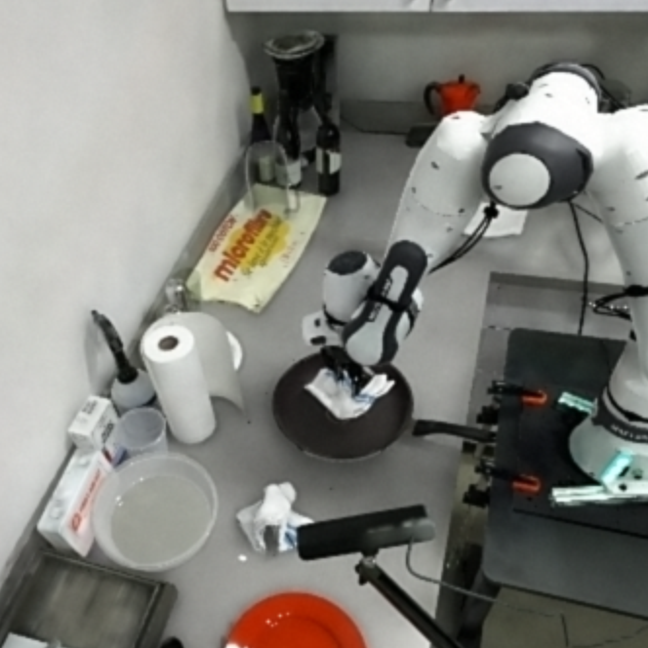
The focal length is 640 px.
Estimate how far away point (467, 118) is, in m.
0.839
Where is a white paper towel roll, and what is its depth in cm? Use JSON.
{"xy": [172, 342], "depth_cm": 133.3}
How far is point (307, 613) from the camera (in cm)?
119.5
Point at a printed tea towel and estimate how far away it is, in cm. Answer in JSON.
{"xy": [237, 264], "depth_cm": 185.1}
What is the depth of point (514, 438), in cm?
123.3
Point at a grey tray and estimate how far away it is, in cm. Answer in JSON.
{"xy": [79, 598], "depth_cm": 124.6}
